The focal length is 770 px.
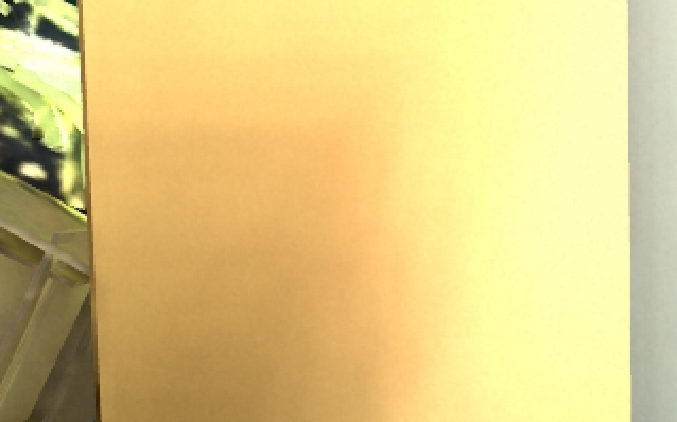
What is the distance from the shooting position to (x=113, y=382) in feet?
0.214

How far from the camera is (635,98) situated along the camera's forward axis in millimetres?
64

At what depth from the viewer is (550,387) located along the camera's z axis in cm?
6.1

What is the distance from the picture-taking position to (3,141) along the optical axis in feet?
1.124

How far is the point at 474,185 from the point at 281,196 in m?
0.016

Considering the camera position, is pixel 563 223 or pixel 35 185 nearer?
pixel 563 223

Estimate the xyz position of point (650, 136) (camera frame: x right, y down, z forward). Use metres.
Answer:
(0.027, -0.006, 0.064)

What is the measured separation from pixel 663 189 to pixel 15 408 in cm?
32.0

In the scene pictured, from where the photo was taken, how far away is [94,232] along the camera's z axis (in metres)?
0.066

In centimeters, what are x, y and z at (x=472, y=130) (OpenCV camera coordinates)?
(1.1, -0.6, 6.2)

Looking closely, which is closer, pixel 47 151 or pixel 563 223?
pixel 563 223

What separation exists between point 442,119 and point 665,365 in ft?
0.093

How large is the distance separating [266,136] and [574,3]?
1.06 inches

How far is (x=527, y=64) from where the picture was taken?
0.203 ft

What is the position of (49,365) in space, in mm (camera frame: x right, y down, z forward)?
(-125, 68, 344)

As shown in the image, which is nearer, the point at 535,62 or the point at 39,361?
the point at 535,62

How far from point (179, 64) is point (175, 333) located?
22 mm

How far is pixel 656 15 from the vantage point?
0.064m

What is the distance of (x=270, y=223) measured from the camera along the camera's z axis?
0.210 ft

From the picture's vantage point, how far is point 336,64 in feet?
0.209
